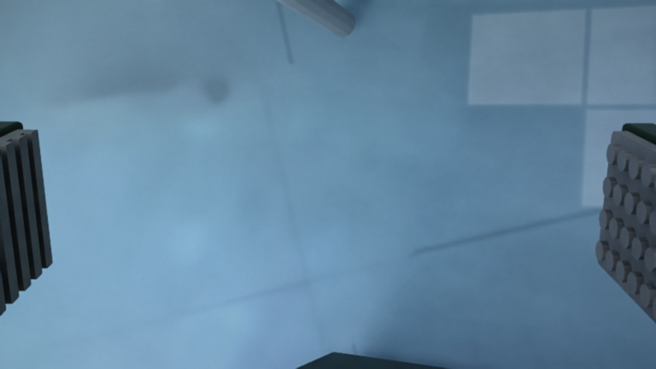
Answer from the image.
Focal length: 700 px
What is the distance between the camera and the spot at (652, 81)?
847 mm

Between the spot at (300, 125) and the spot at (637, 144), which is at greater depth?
the spot at (300, 125)

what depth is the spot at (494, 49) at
925 mm

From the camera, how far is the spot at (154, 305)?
1129 mm

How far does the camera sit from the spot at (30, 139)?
104 mm

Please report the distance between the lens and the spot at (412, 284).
958 mm

